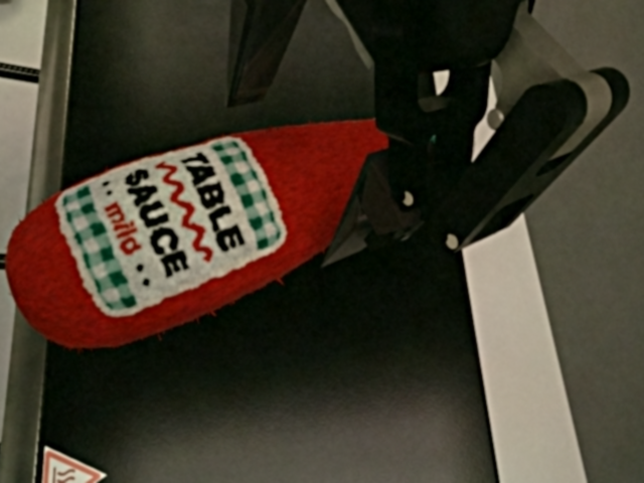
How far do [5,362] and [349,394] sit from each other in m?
0.33

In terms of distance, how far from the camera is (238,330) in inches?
10.56

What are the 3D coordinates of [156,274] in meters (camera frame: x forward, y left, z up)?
(0.209, 0.065, -0.013)

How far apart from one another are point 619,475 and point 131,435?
44.9 centimetres

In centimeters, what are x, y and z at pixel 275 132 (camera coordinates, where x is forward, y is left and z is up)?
(24.4, 2.1, 5.0)

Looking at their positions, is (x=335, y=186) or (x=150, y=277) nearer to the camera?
(x=150, y=277)

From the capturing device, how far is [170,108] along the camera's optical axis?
30.5cm

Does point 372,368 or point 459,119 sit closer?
point 459,119

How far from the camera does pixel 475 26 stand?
117 mm

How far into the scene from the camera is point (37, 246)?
20.4cm

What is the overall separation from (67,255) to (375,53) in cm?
13.9

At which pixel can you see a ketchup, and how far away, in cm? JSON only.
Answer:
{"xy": [261, 221], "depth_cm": 22.2}

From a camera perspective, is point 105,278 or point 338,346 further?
point 338,346

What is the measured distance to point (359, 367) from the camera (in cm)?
26.6

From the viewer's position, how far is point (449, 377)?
0.27 meters

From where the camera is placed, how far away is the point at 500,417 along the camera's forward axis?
45.2 cm

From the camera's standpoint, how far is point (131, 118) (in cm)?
30.1

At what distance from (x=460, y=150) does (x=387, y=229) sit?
0.108ft
